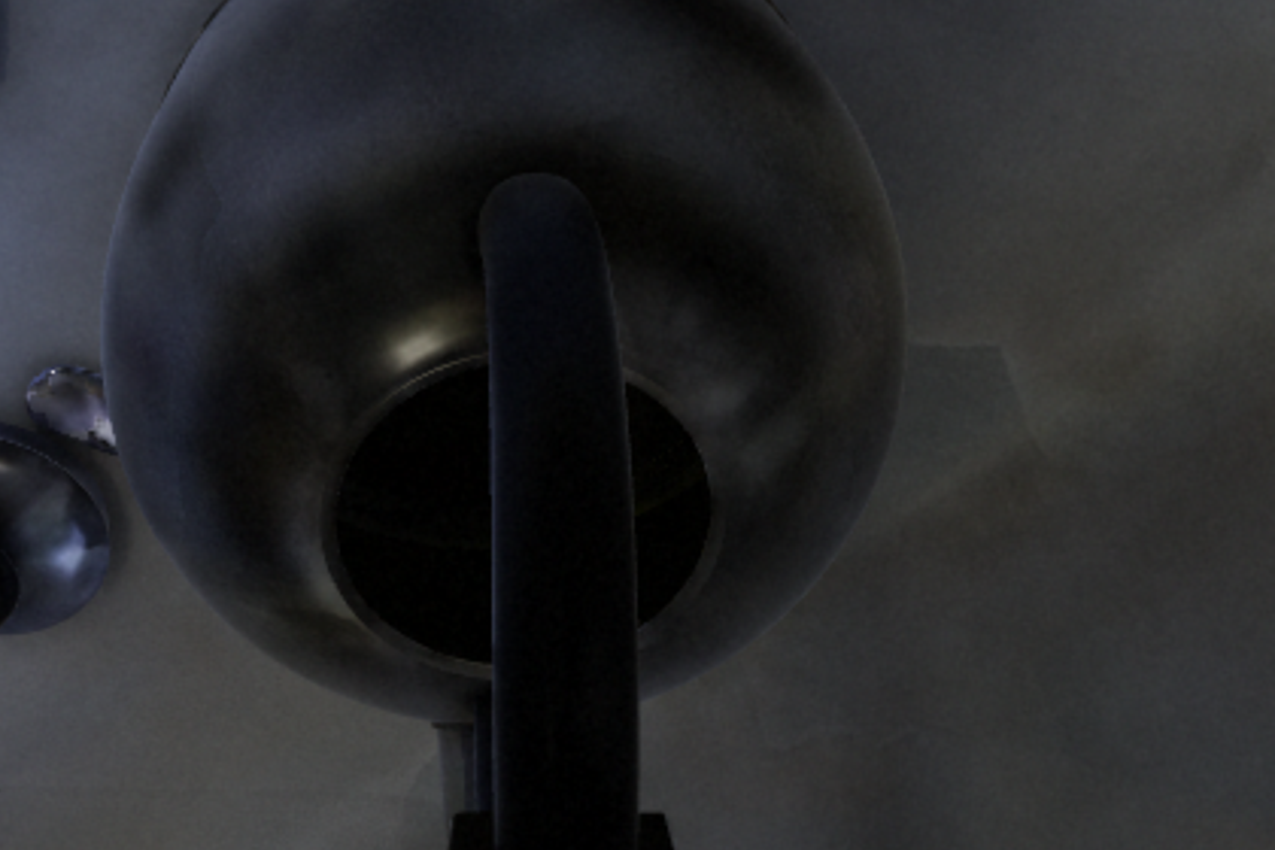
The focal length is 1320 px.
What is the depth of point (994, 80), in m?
0.36
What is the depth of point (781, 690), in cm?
42.9
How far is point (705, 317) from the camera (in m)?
0.24
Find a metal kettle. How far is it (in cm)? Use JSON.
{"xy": [635, 220], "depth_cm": 23.3}
